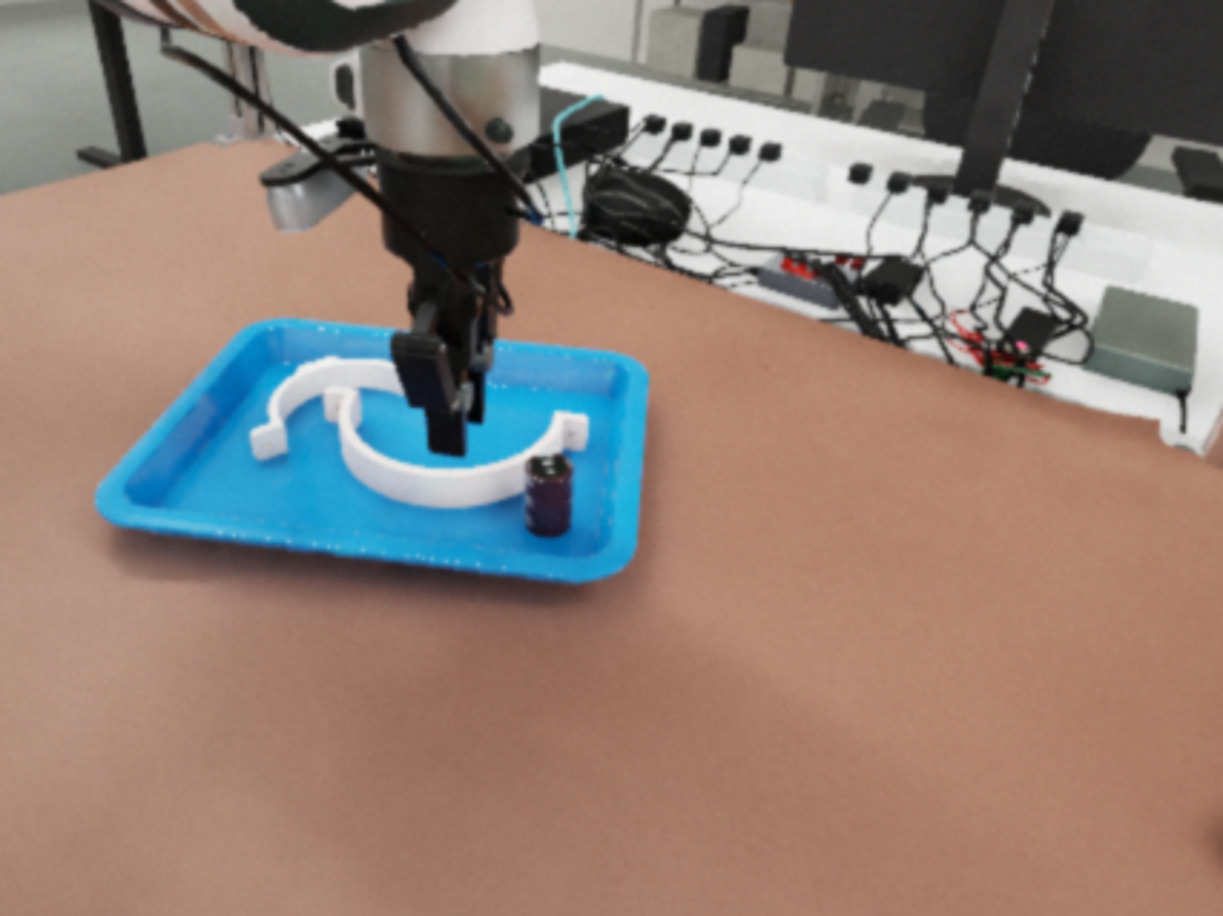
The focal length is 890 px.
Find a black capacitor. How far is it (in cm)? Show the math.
Location: (541, 503)
Opposite edges: (548, 453), (548, 536)
Size in the image = 536 − 453 = 83 px
Real size ≈ 5.3 cm
Distance = focal length × real size / size in the image = 890 × 5.3 / 83 = 56.8 cm
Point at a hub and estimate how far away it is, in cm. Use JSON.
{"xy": [805, 279], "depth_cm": 90.9}
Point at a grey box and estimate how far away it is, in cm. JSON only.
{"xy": [1123, 346], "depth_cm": 80.8}
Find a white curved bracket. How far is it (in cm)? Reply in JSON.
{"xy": [409, 486], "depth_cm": 59.0}
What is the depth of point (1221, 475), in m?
0.67
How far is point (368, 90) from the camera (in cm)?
42.4
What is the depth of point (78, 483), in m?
0.60
